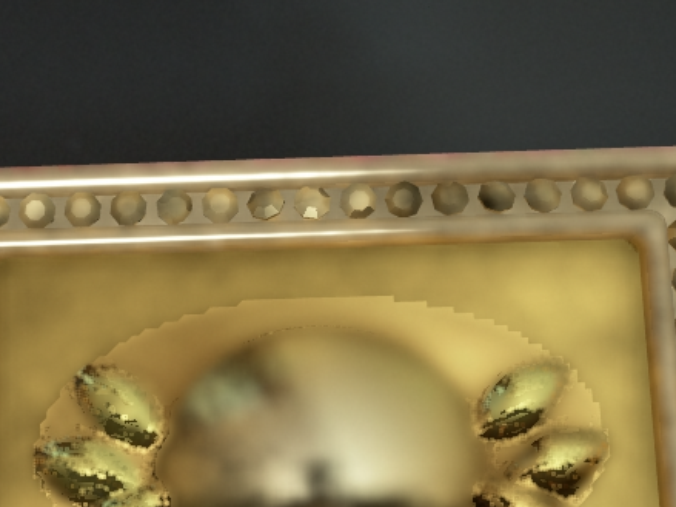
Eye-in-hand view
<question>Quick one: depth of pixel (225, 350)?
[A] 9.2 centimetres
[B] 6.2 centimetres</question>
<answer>B</answer>
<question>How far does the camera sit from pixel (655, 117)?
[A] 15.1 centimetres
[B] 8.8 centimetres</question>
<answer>A</answer>
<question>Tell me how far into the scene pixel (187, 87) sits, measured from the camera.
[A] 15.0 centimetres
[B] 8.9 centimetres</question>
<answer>A</answer>
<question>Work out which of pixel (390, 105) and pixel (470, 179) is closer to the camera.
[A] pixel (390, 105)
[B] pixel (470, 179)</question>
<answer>B</answer>
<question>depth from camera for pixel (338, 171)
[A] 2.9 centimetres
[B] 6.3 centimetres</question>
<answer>B</answer>
